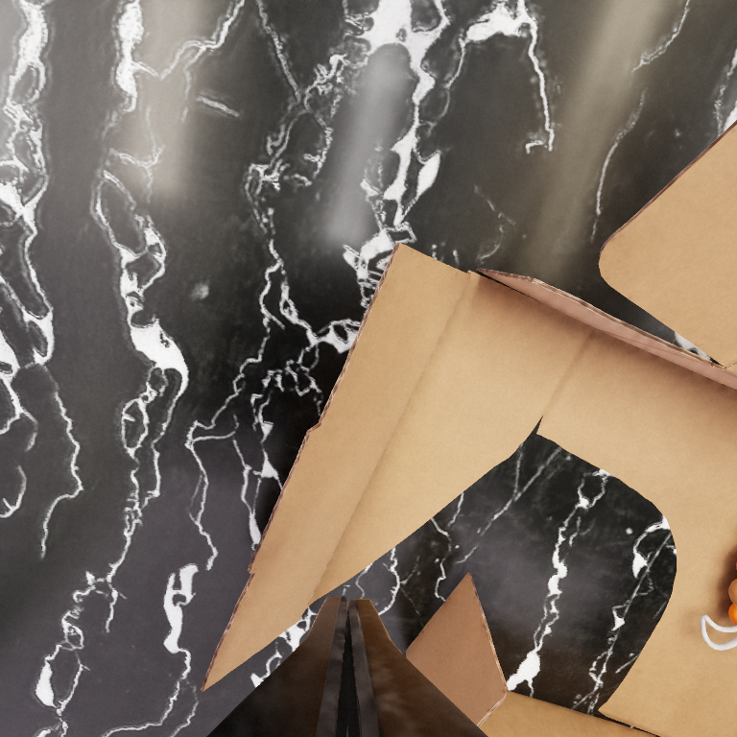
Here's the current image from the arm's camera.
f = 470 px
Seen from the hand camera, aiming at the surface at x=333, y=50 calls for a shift up.
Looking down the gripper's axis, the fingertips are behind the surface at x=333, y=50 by 29 mm.
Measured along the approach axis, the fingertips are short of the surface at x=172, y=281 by 58 mm.
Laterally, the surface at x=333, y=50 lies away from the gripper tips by 4 mm to the left.
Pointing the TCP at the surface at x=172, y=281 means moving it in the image up.
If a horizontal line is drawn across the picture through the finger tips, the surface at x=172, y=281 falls above it.
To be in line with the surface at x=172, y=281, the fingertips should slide 69 mm to the left.
